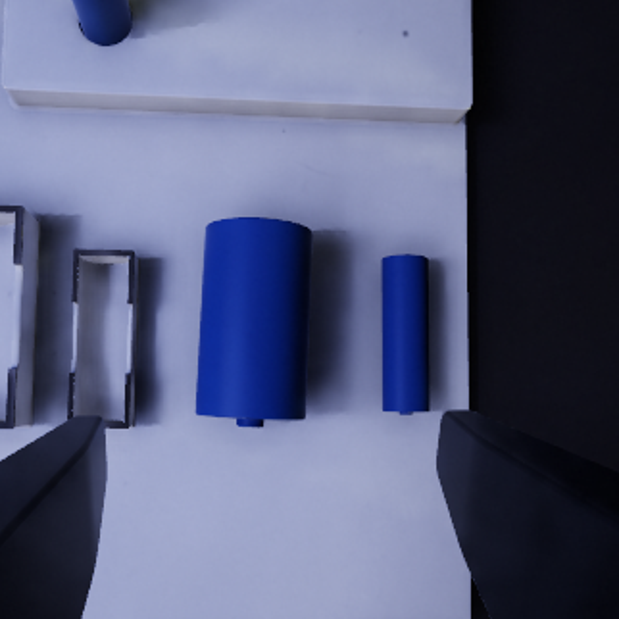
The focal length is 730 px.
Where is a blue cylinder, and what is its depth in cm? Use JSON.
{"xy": [410, 302], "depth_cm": 22.8}
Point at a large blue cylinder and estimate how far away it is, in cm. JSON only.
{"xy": [239, 298], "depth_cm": 20.7}
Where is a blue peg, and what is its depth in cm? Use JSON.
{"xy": [112, 25], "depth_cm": 22.1}
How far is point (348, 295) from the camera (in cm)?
24.3
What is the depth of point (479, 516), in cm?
9.5
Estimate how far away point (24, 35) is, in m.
0.228
